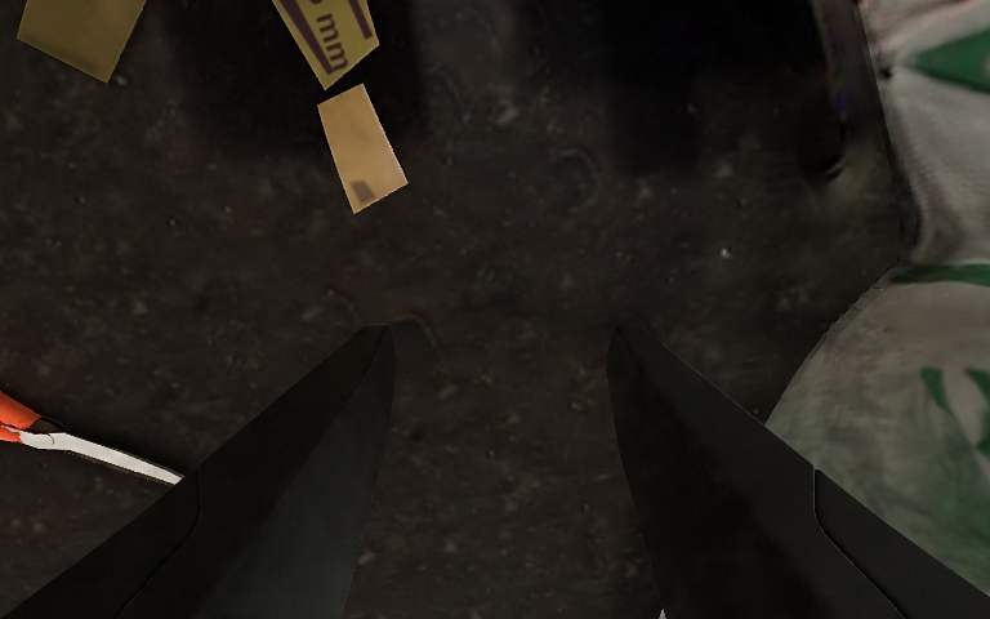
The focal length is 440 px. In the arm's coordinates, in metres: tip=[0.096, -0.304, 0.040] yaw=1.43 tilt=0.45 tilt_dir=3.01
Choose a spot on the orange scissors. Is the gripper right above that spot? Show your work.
Orange scissors: at (26, 430)
Where the gripper would land: (500, 298)
Offset right in the picture ≈ -0.146 m
Offset up in the picture ≈ -0.040 m
Picture right, in the arm's axes = (cos(yaw), sin(yaw)) = (cos(1.43), sin(1.43)) = (0.140, 0.990)
Picture up, in the arm's axes = (-sin(yaw), cos(yaw)) = (-0.990, 0.140)
Move = offset right × picture right + offset up × picture up = -0.146 × (0.140, 0.990) + (-0.040) × (-0.990, 0.140) = (0.019, -0.150) m
New position = tip + move = (0.096, -0.304) + (0.019, -0.150) = (0.115, -0.454) m
Length of the move = √(0.019² + (-0.150)²) = 0.151 m
Lined up (within 0.02 m)? 0.151 ≥ 0.02, so no
